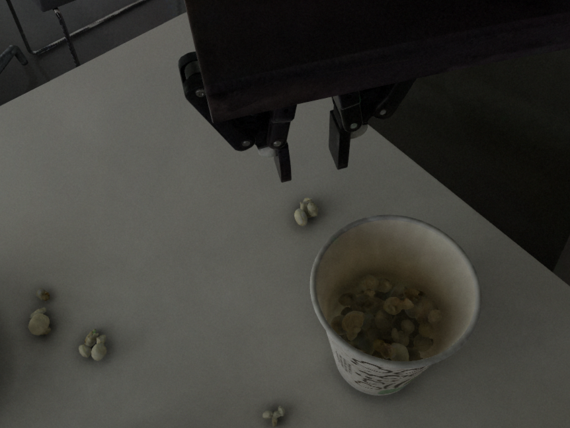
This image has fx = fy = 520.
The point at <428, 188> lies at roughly 45 cm from the camera.
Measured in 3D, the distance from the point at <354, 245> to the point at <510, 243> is 17 cm.
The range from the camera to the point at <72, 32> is 178 cm.
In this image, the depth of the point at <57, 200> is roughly 47 cm.
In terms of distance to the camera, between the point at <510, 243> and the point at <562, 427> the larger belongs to the point at <510, 243>.
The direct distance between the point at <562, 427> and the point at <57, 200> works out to 43 cm.
